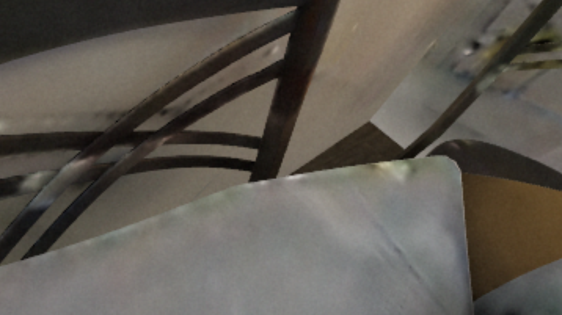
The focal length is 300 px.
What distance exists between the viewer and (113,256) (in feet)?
0.520

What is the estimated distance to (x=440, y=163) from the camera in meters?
0.296

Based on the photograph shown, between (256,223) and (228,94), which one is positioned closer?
(256,223)

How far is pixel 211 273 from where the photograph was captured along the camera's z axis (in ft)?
0.574

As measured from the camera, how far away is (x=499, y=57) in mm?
806

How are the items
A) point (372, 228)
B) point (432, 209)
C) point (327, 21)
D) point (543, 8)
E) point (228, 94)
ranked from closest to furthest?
point (372, 228), point (432, 209), point (327, 21), point (228, 94), point (543, 8)

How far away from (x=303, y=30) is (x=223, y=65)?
82mm

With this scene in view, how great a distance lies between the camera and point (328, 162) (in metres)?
1.307

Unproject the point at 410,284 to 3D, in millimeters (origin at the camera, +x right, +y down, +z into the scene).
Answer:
(77, 83, 225)

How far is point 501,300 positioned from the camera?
221mm

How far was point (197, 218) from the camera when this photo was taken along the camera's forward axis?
0.618 feet

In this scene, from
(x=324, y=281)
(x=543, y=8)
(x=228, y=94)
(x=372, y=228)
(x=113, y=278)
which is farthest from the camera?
(x=543, y=8)

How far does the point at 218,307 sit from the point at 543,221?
30.4cm

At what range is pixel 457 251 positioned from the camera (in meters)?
0.252

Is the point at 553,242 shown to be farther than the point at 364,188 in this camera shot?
Yes

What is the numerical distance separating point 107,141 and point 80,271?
0.149 meters

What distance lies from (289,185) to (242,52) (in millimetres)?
148

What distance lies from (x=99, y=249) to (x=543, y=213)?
376 millimetres

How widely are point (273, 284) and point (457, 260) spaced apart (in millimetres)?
135

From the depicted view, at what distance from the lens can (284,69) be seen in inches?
12.97

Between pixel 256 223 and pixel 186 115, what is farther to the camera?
pixel 186 115

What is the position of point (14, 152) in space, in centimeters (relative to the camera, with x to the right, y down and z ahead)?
(-22.2, -0.4, 20.0)

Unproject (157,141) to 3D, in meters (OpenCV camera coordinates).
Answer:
(-0.139, -0.018, 0.305)
